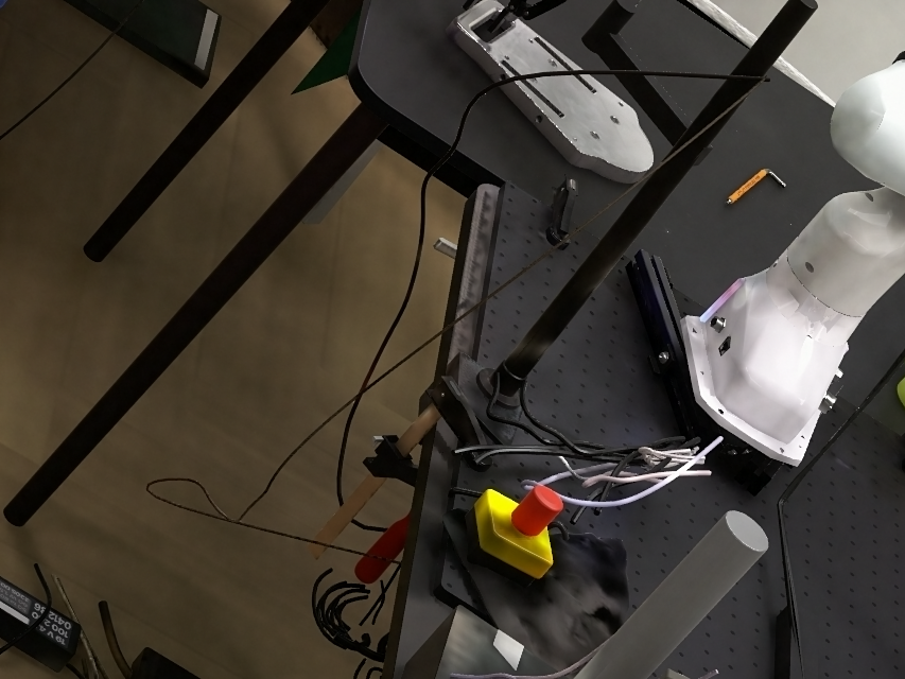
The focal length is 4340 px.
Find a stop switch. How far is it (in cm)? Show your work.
Pixel: (517, 544)
Edge pixels: (465, 523), (549, 539)
Apparent size = sqrt((549 - 465)^2 + (539 - 523)^2) = 86 px
True size ≈ 8.3 cm
Depth = focal length * true size / apparent size = 4340 * 8.3 / 86 = 418.9 cm
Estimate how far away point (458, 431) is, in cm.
436.7
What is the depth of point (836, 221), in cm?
462.1
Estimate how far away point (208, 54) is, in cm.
630.0
